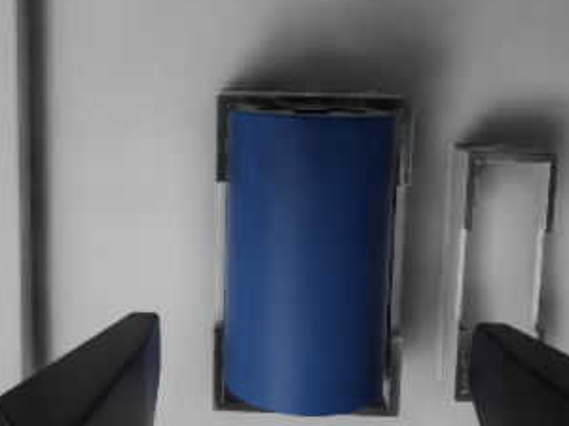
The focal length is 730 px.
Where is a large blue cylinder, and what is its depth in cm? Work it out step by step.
Pixel: (319, 171)
Opposite edges: (226, 259), (388, 263)
Apparent size = √((388 − 226)² + (263 − 259)²) = 162 px
Actual size ≈ 3.2 cm
Distance = focal length × actual size / apparent size = 730 × 3.2 / 162 = 14.4 cm
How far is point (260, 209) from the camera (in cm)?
13.7
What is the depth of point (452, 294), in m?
0.162
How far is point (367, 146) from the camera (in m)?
0.134
